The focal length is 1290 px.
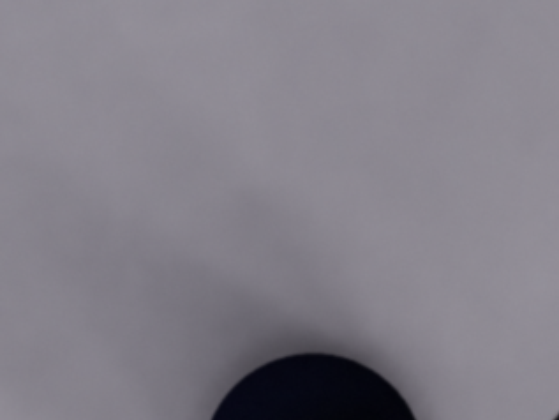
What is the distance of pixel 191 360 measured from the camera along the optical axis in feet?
1.212

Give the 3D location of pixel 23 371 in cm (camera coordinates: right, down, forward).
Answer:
(-7.2, 4.6, 37.2)

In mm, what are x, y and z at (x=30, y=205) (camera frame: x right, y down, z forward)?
(-70, -1, 369)

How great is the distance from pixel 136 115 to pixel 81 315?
0.192 feet

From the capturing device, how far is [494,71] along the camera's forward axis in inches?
14.19

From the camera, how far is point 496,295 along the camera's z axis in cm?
36.4

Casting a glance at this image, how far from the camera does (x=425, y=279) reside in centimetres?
36.5

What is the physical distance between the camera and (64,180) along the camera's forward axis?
0.368m

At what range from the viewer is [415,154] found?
1.191 ft

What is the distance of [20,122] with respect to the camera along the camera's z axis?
1.208 feet

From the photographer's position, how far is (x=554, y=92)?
14.17 inches

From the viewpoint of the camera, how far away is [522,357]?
36.5 centimetres

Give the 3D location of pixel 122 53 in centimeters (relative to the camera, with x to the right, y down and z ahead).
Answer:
(-4.4, -4.4, 36.6)
